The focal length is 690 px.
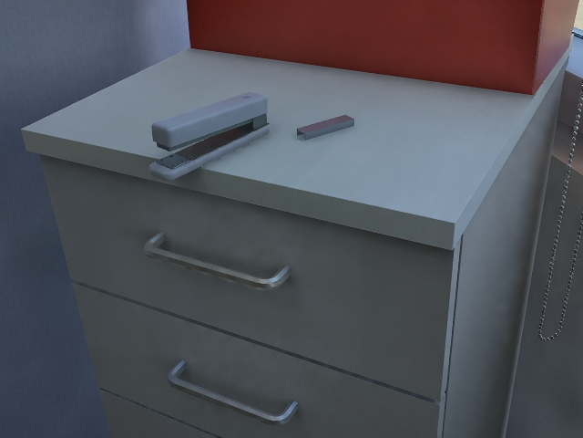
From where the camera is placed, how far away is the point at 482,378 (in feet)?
2.427

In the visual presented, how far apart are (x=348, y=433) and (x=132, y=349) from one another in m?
0.251

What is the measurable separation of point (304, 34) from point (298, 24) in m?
0.012

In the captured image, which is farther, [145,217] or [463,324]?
[145,217]

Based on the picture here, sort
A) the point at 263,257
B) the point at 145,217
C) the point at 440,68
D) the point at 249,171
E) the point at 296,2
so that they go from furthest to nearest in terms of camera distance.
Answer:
the point at 296,2 > the point at 440,68 > the point at 145,217 > the point at 263,257 > the point at 249,171

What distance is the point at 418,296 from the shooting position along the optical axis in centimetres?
51.6

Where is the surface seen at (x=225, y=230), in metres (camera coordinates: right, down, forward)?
(-0.056, 0.010, 0.582)

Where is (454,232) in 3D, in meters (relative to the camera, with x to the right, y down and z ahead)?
(0.109, 0.009, 0.462)

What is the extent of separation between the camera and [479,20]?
637mm

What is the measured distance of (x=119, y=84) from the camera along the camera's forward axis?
0.724m

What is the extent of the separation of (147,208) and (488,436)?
0.573 m

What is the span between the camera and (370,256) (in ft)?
1.708

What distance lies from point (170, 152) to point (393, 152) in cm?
18.3

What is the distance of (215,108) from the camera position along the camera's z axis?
21.79 inches

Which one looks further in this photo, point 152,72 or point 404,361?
point 152,72

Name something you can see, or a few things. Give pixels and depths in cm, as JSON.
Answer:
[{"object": "stapler", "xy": [229, 119], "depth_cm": 55.5}]

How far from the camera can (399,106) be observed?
0.638 m

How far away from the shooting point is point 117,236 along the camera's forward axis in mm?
656
